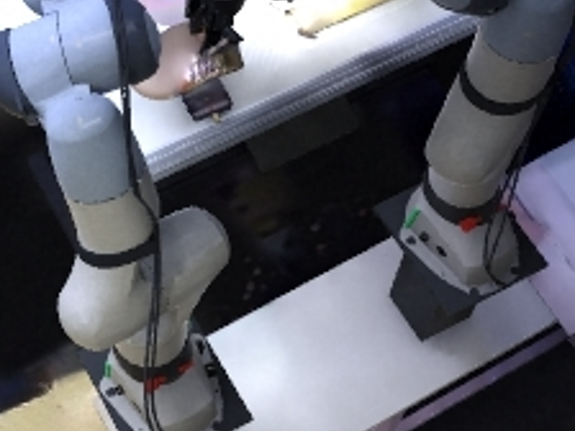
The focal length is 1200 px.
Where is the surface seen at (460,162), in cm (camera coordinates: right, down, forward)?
(23.7, -7.3, 168.6)

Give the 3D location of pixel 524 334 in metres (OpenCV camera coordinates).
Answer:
(0.441, 0.224, 2.291)

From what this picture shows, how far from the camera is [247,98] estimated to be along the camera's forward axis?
7.034 feet

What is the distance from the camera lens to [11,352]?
266.4 cm

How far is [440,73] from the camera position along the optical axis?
9.966 feet

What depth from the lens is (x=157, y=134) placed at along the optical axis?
209.6 cm

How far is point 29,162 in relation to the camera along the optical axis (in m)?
2.842

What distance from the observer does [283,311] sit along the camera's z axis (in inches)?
89.64

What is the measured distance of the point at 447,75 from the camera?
3008 mm

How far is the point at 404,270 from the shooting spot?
2177 millimetres

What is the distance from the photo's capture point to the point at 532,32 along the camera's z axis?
1521 millimetres

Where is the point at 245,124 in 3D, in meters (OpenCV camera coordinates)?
(-0.076, -0.161, 2.125)

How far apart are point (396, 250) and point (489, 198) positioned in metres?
0.463
